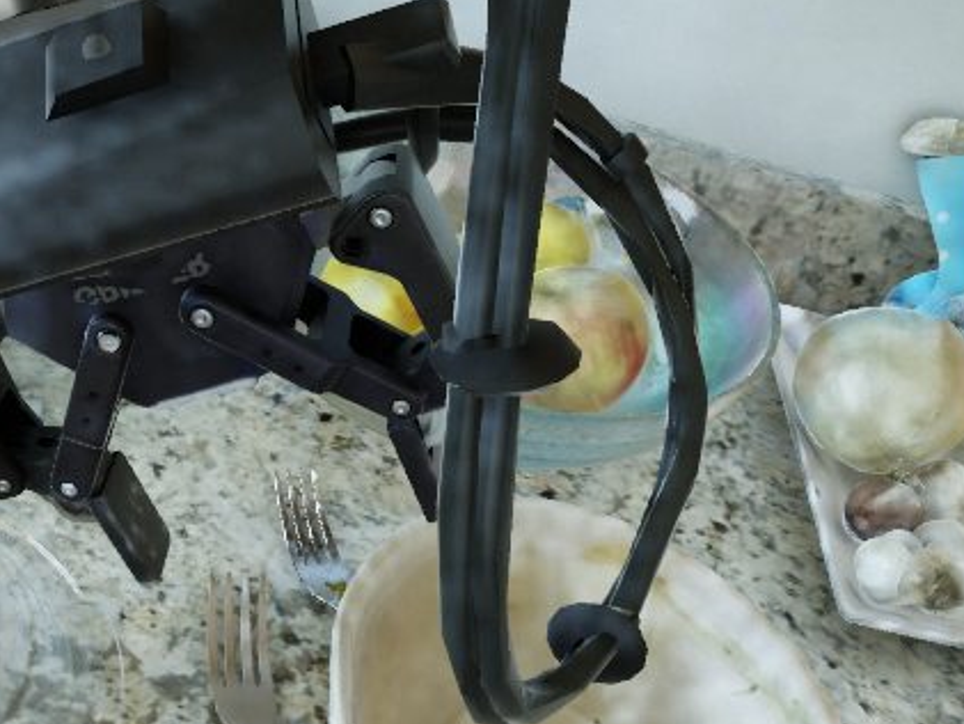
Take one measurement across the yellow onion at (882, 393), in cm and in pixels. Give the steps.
True size ≈ 8.8 cm
Edge pixels: (860, 471), (908, 309)
Size in pixels = √((908 - 860)² + (471 - 309)²) = 169 px
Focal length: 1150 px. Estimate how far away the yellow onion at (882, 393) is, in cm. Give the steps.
Depth = focal length × true size / size in pixels = 1150 × 8.8 / 169 = 59.9 cm
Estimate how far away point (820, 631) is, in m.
0.560
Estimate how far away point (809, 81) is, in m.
0.680
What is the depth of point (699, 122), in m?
0.706
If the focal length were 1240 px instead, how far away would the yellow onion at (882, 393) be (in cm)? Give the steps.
Depth = focal length × true size / size in pixels = 1240 × 8.8 / 169 = 64.6 cm
